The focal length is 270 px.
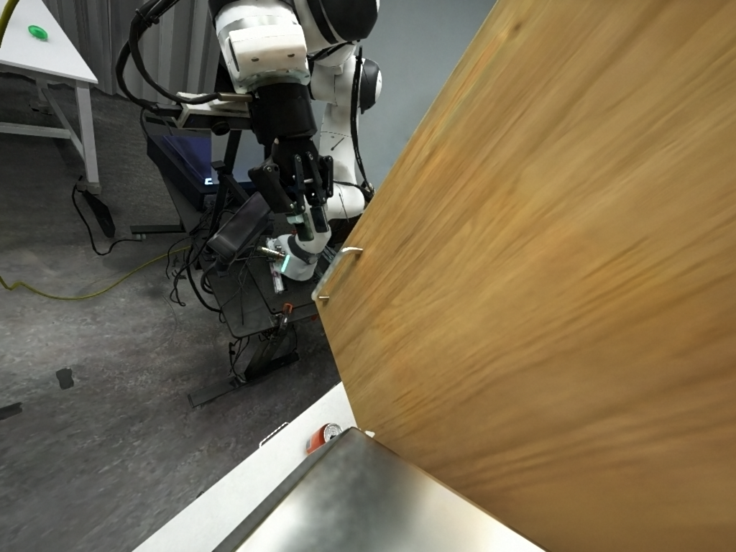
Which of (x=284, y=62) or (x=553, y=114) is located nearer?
(x=553, y=114)

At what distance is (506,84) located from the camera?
0.676ft

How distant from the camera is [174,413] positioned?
1337 mm

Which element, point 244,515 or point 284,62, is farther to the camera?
point 244,515

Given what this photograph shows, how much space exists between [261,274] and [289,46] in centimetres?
88.1

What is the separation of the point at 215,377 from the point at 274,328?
876 millimetres

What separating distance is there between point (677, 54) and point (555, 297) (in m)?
0.136

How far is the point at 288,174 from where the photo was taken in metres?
0.330

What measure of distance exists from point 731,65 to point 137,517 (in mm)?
1773

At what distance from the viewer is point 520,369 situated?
0.193 m

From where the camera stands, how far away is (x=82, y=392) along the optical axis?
4.015 feet

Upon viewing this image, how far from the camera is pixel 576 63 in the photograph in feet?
0.564

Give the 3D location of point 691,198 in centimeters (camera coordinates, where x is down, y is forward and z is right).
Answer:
(-3.8, 13.4, 15.8)

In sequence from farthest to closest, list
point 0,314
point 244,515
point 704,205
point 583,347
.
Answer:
1. point 0,314
2. point 244,515
3. point 583,347
4. point 704,205

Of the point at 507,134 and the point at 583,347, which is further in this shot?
the point at 507,134

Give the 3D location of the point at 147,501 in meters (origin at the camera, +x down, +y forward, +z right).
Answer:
(0.917, 1.116, -0.897)

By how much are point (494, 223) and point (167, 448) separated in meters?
1.663

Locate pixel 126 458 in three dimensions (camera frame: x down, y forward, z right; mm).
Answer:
(775, 1161, -1024)

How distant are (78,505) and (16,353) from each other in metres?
0.714

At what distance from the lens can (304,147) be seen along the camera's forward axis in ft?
1.147

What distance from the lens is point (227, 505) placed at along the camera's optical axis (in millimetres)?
595

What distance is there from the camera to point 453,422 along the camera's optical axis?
0.234 meters

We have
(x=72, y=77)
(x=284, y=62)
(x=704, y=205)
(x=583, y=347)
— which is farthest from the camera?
(x=72, y=77)
